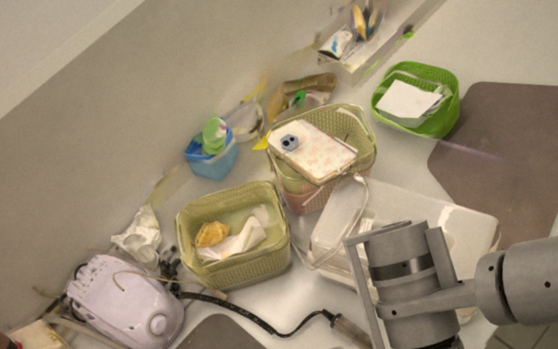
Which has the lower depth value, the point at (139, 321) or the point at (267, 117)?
point at (139, 321)
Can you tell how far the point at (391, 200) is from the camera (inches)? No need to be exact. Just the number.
42
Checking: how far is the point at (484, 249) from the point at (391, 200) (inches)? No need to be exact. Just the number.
6
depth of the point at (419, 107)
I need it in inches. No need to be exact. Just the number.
49
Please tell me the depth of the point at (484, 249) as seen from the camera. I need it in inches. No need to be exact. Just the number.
40
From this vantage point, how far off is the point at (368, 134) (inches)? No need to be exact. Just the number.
45
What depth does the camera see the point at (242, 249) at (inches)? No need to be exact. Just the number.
45
